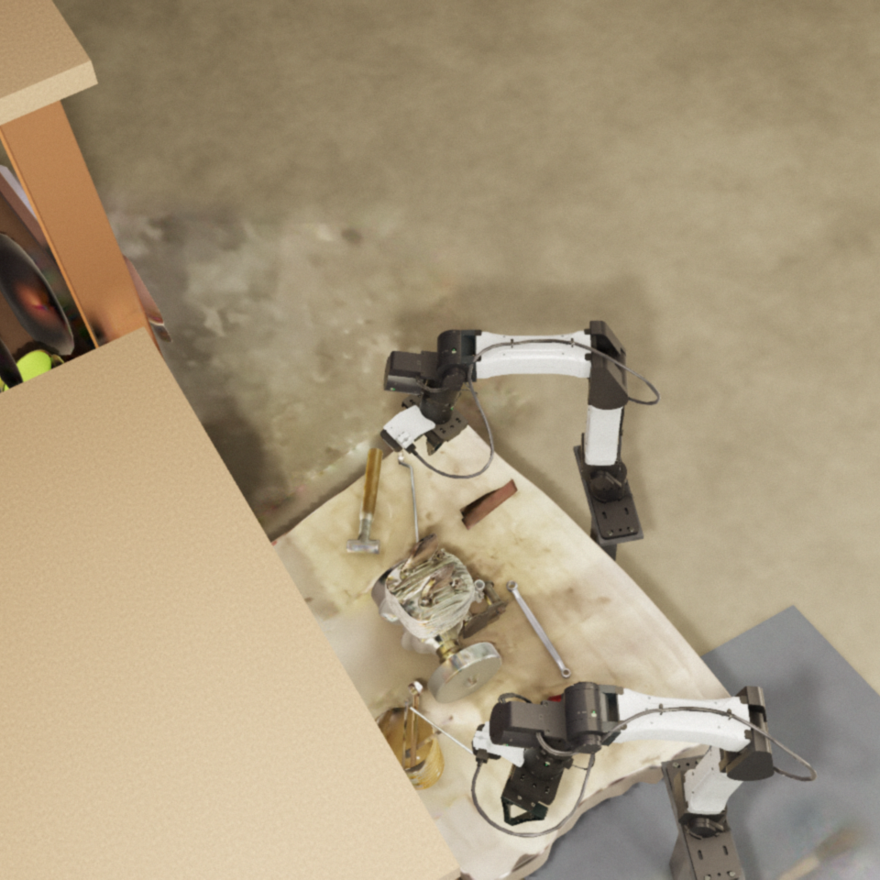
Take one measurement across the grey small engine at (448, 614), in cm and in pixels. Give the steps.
True size ≈ 20.6 cm
Edge pixels: (401, 646), (494, 584)
Size in the image = √((494 − 401)² + (646 − 584)²) = 112 px
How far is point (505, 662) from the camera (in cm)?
245.0
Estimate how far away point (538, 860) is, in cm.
232.4
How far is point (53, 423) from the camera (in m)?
2.004
